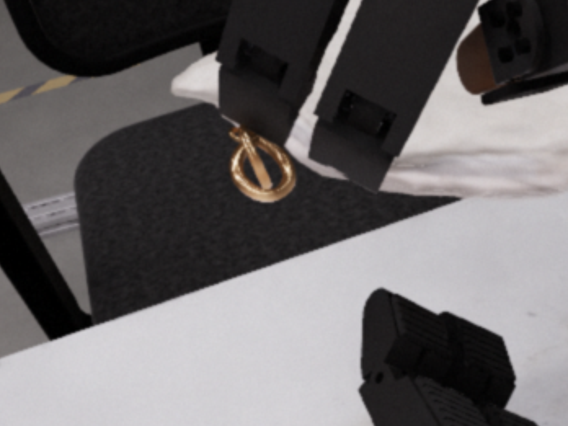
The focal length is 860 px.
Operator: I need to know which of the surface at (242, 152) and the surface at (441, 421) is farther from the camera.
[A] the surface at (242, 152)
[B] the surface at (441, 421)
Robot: A
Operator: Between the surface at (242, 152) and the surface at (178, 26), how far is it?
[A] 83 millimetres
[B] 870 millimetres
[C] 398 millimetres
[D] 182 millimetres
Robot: B
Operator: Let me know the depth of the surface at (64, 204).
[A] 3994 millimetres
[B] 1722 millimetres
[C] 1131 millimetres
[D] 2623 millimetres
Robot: B
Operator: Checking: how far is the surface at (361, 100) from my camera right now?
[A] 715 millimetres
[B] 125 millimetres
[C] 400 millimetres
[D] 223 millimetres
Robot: D
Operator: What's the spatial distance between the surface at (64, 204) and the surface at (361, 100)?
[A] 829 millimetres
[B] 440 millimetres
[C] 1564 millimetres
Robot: C
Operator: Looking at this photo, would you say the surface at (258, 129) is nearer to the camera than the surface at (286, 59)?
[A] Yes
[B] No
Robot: B
